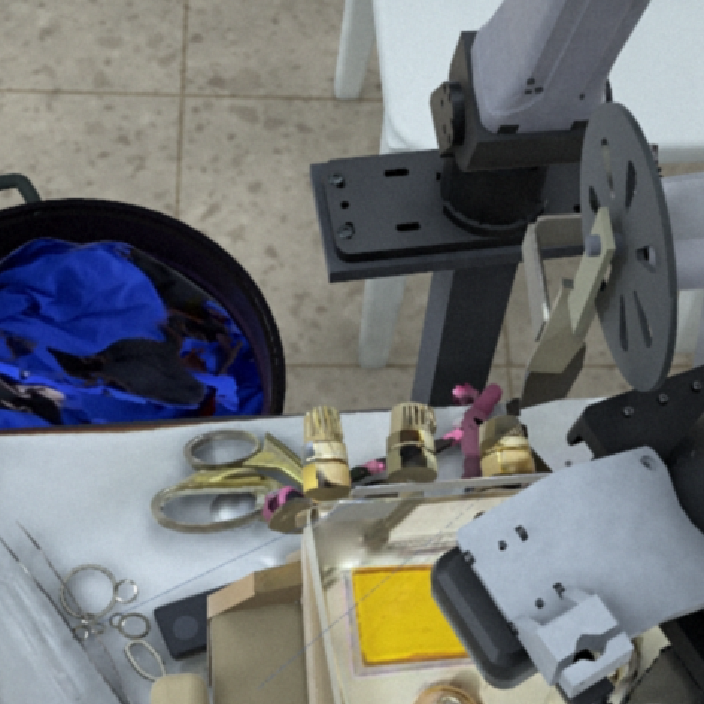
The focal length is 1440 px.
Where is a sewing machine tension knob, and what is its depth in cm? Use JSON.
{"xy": [319, 449], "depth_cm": 57.6}
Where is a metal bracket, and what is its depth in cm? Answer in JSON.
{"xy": [558, 363], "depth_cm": 58.6}
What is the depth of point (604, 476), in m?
0.425
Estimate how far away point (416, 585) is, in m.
0.532
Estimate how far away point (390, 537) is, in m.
0.541
